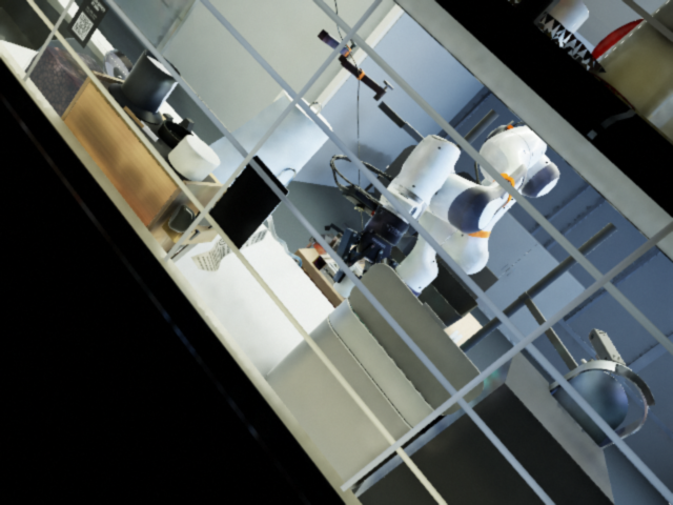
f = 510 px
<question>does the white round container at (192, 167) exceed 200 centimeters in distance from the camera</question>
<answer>No.</answer>
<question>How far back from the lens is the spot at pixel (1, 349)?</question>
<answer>About 80.5 centimeters.</answer>
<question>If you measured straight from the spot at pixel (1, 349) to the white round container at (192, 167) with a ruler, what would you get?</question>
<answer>About 41.7 centimeters.</answer>
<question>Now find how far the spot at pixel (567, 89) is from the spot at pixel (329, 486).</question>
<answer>About 54.8 centimeters.</answer>
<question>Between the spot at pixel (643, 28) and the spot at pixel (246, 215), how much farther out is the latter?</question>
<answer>About 17.1 centimeters.</answer>
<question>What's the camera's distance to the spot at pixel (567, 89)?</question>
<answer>About 54.0 centimeters.</answer>
